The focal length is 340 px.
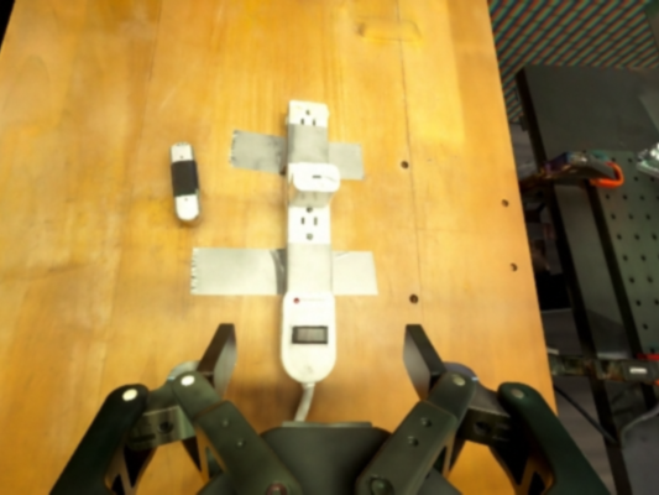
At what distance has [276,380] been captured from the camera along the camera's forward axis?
0.314 m

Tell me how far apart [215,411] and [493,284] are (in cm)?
36.3

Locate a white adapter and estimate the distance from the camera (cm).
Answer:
(313, 188), 29.6 cm

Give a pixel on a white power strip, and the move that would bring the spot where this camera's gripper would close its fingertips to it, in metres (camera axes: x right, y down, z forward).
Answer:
(320, 313), offset (-0.003, 0.018, 0.127)

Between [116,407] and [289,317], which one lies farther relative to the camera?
[289,317]

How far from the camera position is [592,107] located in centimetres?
47.7

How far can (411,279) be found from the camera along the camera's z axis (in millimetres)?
371

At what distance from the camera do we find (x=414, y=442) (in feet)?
0.319

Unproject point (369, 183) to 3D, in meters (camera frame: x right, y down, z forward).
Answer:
(0.045, -0.073, 0.390)

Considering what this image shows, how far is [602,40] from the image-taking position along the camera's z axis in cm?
105.9

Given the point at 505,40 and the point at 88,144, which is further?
the point at 505,40

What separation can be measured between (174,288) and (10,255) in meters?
0.148

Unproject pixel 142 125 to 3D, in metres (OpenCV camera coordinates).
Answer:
(-0.200, -0.130, 0.350)

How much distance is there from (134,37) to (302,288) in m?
0.348

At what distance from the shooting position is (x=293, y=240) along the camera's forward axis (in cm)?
32.4

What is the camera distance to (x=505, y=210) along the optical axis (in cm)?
42.0

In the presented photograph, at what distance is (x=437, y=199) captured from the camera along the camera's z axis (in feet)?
1.325
